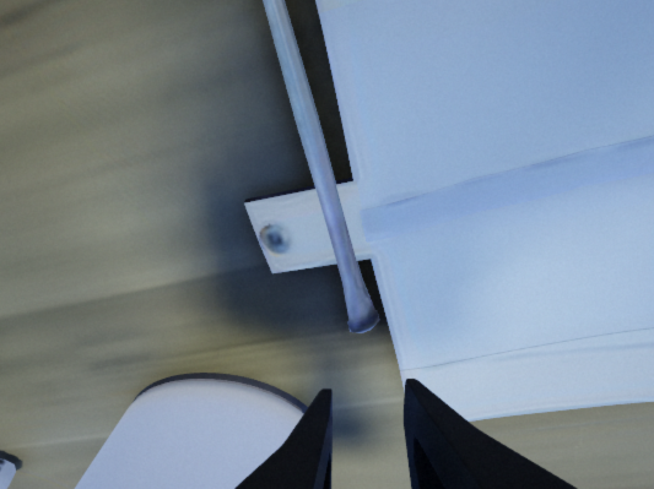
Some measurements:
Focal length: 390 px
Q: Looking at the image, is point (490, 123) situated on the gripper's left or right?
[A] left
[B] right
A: B
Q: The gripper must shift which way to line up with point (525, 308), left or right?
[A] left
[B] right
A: B
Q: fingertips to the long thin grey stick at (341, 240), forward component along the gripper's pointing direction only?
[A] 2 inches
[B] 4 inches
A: A
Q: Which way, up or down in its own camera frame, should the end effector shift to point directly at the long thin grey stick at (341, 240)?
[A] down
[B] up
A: B
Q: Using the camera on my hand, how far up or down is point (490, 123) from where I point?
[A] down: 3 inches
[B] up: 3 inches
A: B
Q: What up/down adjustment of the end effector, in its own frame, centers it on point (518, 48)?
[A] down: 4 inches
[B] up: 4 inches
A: B
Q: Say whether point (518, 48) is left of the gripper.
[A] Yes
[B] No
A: B
